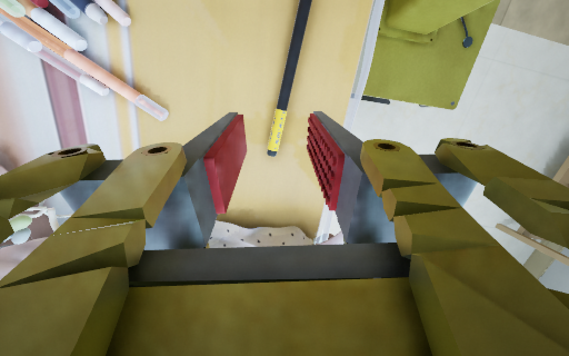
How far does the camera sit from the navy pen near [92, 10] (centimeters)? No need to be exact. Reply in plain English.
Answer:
Roughly 13 cm.
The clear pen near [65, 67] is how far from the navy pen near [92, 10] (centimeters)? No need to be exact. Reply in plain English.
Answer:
Somewhere around 5 cm.
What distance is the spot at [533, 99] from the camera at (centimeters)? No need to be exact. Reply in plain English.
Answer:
The depth is 91 cm.
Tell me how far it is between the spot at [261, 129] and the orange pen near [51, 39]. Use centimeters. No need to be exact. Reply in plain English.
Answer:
My estimate is 16 cm.
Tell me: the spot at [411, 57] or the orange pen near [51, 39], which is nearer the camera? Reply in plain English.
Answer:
That's the orange pen near [51, 39].
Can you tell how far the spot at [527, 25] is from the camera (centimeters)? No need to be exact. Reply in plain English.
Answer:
The spot at [527, 25] sits about 81 cm away.
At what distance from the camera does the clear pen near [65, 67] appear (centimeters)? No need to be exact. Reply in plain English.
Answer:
I'd estimate 14 cm.
